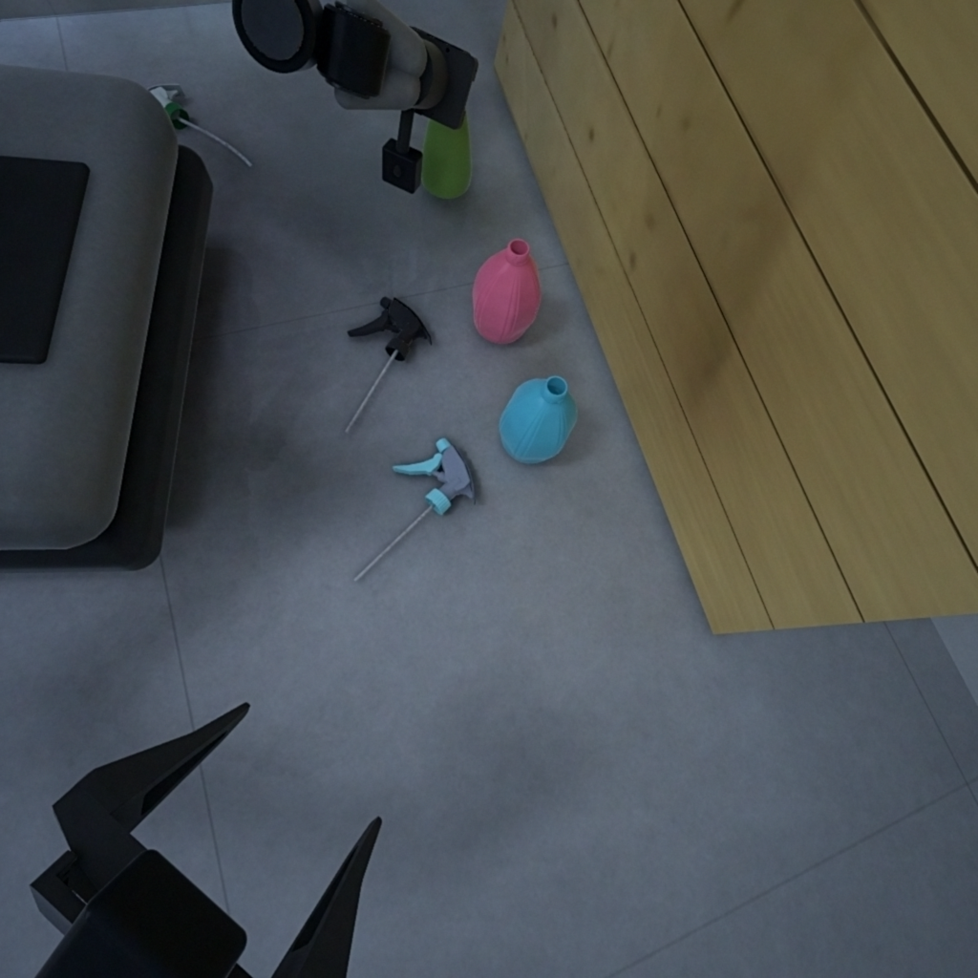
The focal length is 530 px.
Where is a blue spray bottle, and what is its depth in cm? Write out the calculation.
Pixel: (538, 434)
Opposite edges: (509, 403), (569, 434)
Apparent size = sqrt((569 - 509)^2 + (434 - 403)^2) = 68 px
Physical size ≈ 7.6 cm
Distance from the camera = focal length * physical size / apparent size = 530 * 7.6 / 68 = 59.2 cm
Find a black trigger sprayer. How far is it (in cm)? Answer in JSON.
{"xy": [412, 323], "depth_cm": 67.7}
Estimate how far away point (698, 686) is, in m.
0.61
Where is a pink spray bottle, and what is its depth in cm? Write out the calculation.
Pixel: (518, 299)
Opposite edges: (473, 291), (540, 291)
Apparent size = 540 - 473 = 67 px
Physical size ≈ 8.6 cm
Distance from the camera = focal length * physical size / apparent size = 530 * 8.6 / 67 = 68.0 cm
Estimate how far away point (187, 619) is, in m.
0.56
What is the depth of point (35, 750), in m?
0.51
